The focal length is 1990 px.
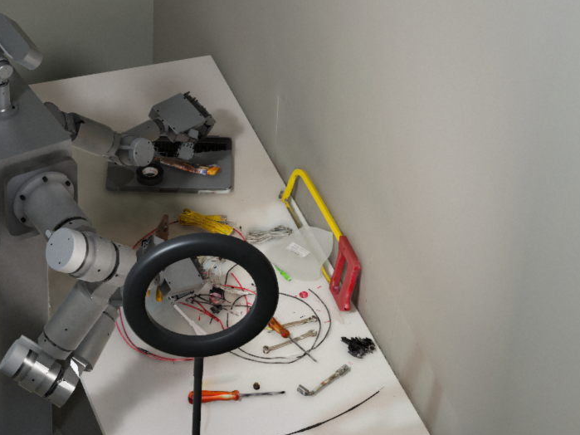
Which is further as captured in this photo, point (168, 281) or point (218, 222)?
point (218, 222)

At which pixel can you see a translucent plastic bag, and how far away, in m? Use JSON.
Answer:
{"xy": [296, 256], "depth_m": 4.674}

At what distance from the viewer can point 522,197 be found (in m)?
3.61

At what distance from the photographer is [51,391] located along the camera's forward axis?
13.129ft

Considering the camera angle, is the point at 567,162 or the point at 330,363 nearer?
the point at 567,162

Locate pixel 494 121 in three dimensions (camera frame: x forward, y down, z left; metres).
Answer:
(3.666, -0.176, -0.376)

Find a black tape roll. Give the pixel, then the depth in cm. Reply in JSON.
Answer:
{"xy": [148, 168], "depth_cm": 487.6}

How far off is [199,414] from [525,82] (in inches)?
34.67

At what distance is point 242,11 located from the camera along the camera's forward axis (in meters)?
4.99

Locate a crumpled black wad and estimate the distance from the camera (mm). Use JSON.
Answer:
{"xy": [358, 350], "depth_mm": 4436}

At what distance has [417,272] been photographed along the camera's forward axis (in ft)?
13.69

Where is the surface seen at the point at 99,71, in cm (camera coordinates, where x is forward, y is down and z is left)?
(587.3, -42.9, 56.0)

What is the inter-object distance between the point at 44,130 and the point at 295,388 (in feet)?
2.68

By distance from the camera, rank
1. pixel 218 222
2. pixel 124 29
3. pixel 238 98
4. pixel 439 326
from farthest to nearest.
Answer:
pixel 124 29 > pixel 238 98 > pixel 218 222 > pixel 439 326

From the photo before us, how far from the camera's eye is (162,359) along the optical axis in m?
4.39

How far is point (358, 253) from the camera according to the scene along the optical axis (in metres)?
4.50

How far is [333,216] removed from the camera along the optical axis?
4.62 m

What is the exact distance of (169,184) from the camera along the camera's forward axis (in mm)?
4854

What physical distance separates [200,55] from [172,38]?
0.875 feet

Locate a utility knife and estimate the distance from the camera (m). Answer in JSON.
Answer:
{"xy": [209, 169], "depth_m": 4.878}

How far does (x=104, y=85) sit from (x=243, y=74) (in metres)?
0.38
